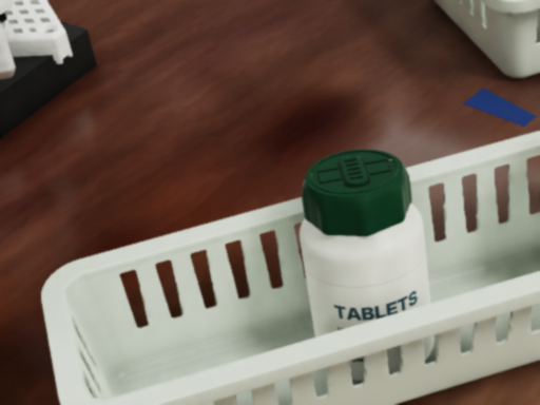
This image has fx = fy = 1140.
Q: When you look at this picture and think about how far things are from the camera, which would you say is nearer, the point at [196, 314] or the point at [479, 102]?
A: The point at [196, 314]
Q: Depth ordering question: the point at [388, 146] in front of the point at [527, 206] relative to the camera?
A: No
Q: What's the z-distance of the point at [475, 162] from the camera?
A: 17.4 inches
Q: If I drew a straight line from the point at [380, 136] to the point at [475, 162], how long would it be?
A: 4.5 inches
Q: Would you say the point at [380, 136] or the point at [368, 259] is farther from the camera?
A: The point at [380, 136]
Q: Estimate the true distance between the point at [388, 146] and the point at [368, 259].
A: 6.3 inches
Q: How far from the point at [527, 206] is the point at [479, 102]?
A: 4.5 inches
